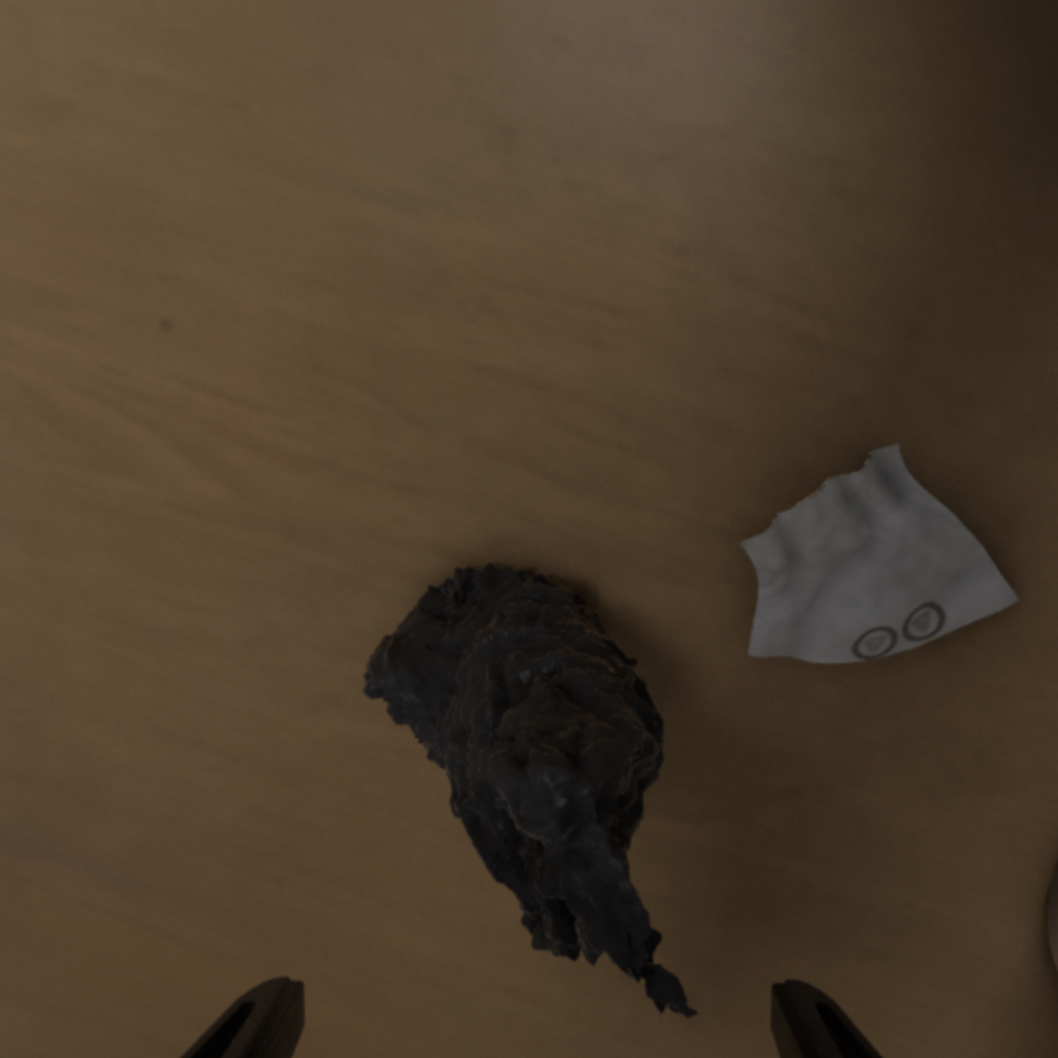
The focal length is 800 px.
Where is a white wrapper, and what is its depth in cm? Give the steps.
Location: (860, 585)
Endpoints: (748, 650), (957, 518)
Span in pixels = √((957 − 748)² + (650 − 518)²) = 247 px
Physical span ≈ 9.2 cm
Distance from the camera = focal length × physical span / span in pixels = 800 × 9.2 / 247 = 29.8 cm
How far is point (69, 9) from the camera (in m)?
0.33
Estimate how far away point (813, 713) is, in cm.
36.6
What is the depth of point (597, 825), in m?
0.19
